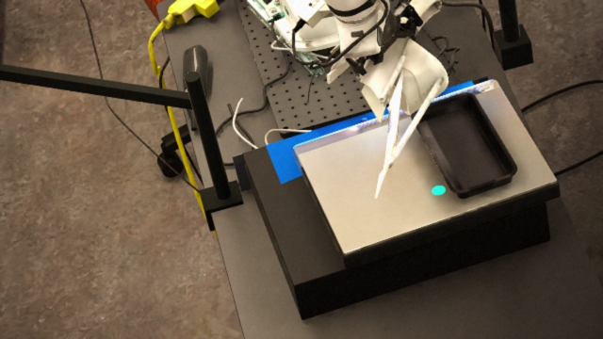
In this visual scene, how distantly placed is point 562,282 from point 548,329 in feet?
0.342

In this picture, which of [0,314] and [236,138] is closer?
[236,138]

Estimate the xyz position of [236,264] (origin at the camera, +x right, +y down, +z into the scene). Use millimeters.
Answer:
(-113, 166, 3661)

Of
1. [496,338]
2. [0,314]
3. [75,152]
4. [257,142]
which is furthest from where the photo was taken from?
[75,152]

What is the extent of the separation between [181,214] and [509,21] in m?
1.240

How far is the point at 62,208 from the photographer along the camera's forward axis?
4969 millimetres

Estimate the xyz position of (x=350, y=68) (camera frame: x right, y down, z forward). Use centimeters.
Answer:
(9.2, -19.2, 397.1)

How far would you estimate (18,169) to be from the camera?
5.099 meters

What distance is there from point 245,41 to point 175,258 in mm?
839

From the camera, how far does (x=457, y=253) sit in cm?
352.9

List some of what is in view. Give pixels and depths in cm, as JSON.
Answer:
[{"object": "black tray", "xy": [474, 161], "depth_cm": 355.7}, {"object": "yellow power outlet splitter", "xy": [189, 8], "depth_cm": 415.4}, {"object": "white curved equipment", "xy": [417, 85], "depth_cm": 346.8}]

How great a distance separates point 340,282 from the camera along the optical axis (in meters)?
3.499

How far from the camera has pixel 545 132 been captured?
16.046 feet

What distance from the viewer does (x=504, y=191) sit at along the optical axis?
137.62 inches

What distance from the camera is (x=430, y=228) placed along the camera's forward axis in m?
3.472

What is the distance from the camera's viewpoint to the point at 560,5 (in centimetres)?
521.7

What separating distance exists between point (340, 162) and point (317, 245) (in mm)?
168

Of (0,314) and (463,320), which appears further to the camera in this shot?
(0,314)
